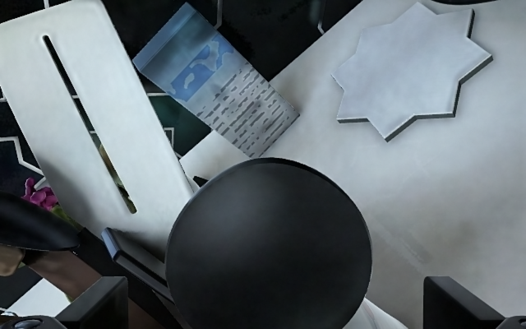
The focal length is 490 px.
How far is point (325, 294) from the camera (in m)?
0.170
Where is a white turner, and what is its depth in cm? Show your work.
Location: (148, 180)
Edges: (38, 164), (154, 108)
Span in the image = sqrt((154 - 38)**2 + (164 - 108)**2) = 129 px
True span ~ 6.6 cm
Distance = focal length * true span / span in the image = 490 * 6.6 / 129 = 25.1 cm
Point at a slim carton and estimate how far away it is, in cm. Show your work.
Location: (227, 106)
Edges: (191, 112), (244, 57)
Span in the image = sqrt((244 - 191)**2 + (112 - 57)**2) = 76 px
True span ~ 6.6 cm
Distance = focal length * true span / span in the image = 490 * 6.6 / 76 = 42.6 cm
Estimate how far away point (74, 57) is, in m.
0.248
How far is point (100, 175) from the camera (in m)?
0.252
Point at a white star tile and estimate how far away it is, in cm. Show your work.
Location: (399, 69)
Edges: (342, 96), (476, 43)
Span in the image = sqrt((476 - 342)**2 + (96 - 43)**2) = 144 px
True span ~ 12.1 cm
Distance = focal length * true span / span in the image = 490 * 12.1 / 144 = 41.2 cm
